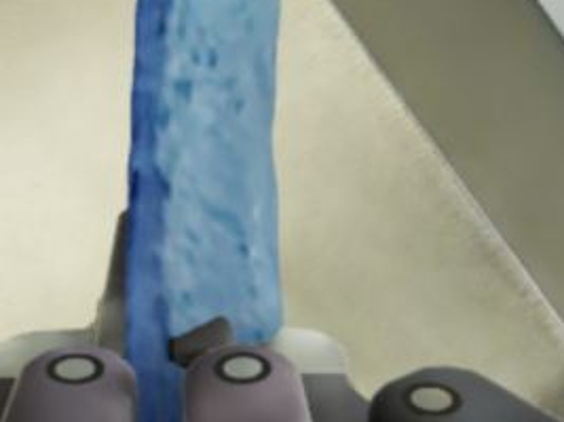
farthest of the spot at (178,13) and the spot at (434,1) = spot at (434,1)
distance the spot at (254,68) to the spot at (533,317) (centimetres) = 27
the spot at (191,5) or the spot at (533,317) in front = spot at (191,5)
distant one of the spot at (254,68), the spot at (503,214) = spot at (503,214)
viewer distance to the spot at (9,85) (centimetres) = 40
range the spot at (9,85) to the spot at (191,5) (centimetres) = 24
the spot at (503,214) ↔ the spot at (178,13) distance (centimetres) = 25
